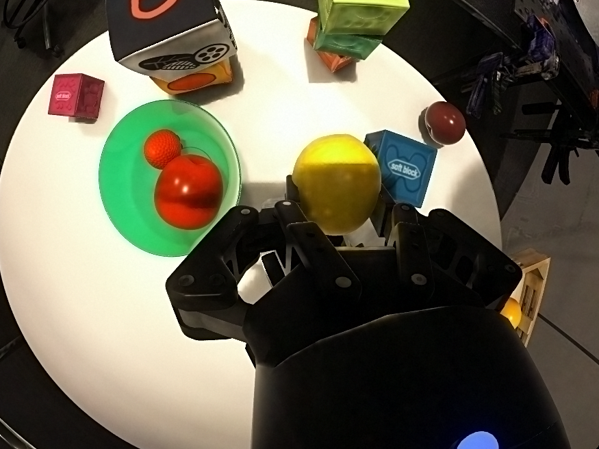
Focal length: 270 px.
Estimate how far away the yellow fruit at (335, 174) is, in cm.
15.0
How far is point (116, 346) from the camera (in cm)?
37.8
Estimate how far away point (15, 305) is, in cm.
37.6
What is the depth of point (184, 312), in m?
0.08
